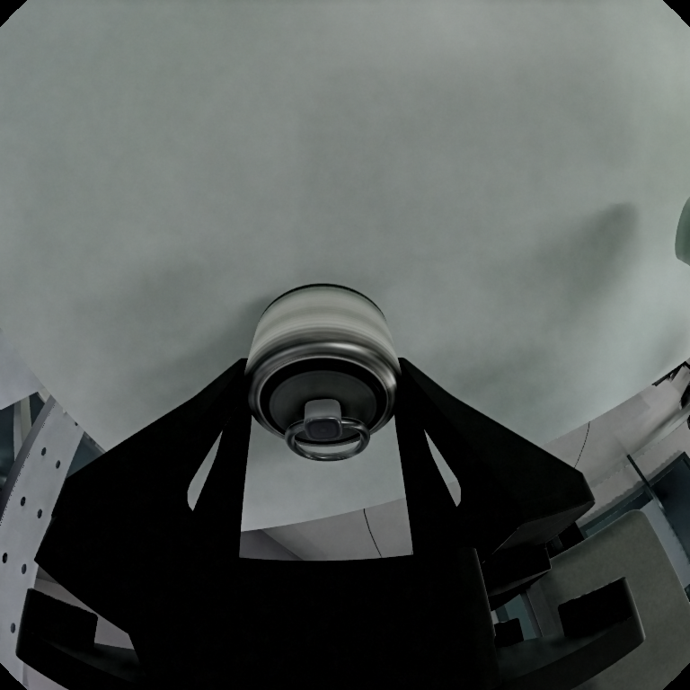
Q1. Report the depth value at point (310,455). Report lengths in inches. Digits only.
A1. 4.4

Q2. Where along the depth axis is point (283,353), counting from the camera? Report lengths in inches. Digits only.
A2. 3.4

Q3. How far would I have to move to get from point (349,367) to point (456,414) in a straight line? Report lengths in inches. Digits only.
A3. 1.2

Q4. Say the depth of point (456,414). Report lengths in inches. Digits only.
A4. 2.8

